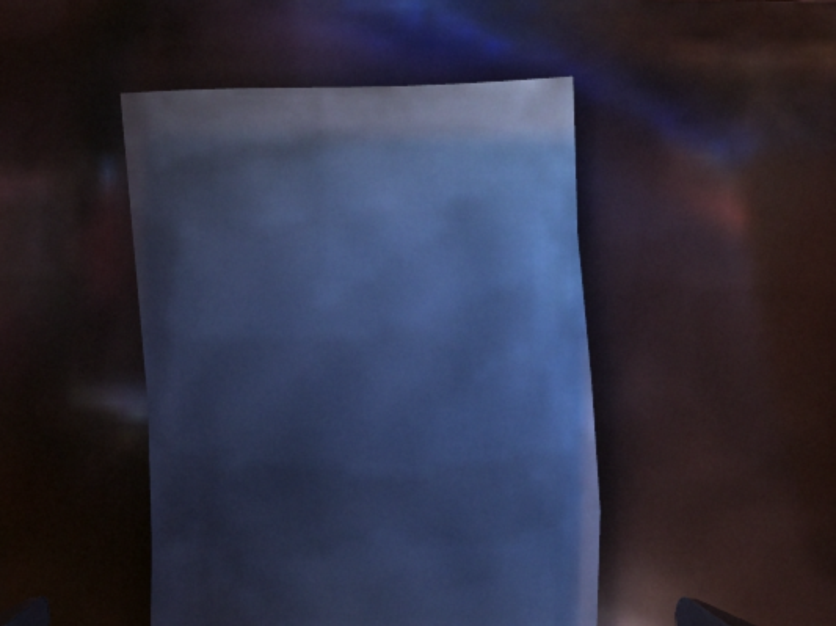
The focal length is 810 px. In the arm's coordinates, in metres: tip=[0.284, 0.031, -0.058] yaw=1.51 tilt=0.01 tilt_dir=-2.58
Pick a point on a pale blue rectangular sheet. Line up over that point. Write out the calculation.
Pale blue rectangular sheet: pixel (405, 364)
Going straight down, the gripper lands at: (358, 560)
Offset right in the picture ≈ 0.007 m
Offset up in the picture ≈ 0.030 m
Picture right, in the arm's axes = (cos(yaw), sin(yaw)) = (cos(1.51), sin(1.51)) = (0.061, 0.998)
Picture up, in the arm's axes = (-sin(yaw), cos(yaw)) = (-0.998, 0.061)
Move = offset right × picture right + offset up × picture up = 0.007 × (0.061, 0.998) + 0.030 × (-0.998, 0.061) = (-0.030, 0.009) m
Target = tip + move = (0.284, 0.031) + (-0.030, 0.009) = (0.254, 0.040) m
Length of the move = √((-0.030)² + 0.009²) = 0.031 m
Lined up to begin with (within 0.02 m)? 0.031 ≥ 0.02, so no
